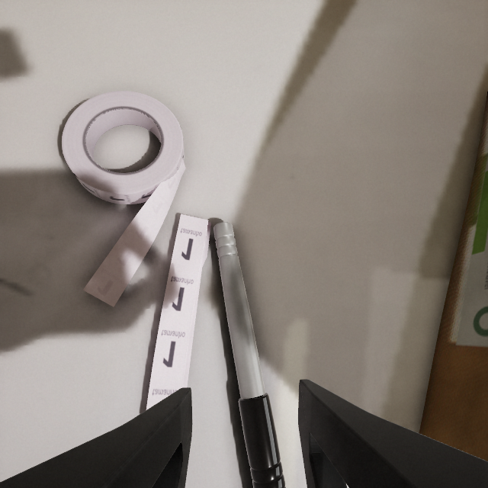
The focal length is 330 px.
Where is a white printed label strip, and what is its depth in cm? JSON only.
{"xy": [168, 342], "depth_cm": 15.9}
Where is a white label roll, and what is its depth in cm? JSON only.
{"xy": [126, 258], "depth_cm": 15.6}
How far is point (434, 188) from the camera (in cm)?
21.3
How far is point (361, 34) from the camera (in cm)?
23.9
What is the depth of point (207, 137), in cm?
19.9
